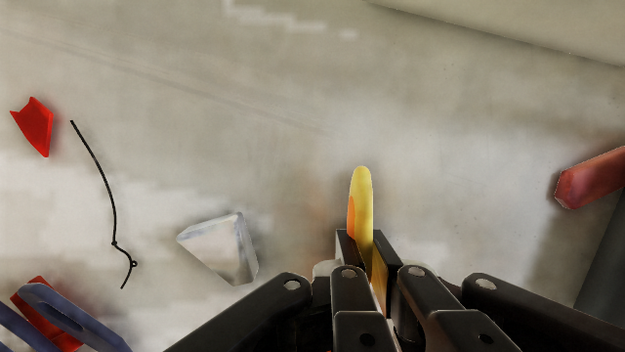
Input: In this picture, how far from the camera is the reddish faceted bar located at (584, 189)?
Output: 119 millimeters.
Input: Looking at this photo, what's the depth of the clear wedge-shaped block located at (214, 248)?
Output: 115 millimeters.
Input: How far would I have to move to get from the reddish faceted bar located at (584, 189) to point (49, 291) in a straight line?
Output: 259 millimeters.
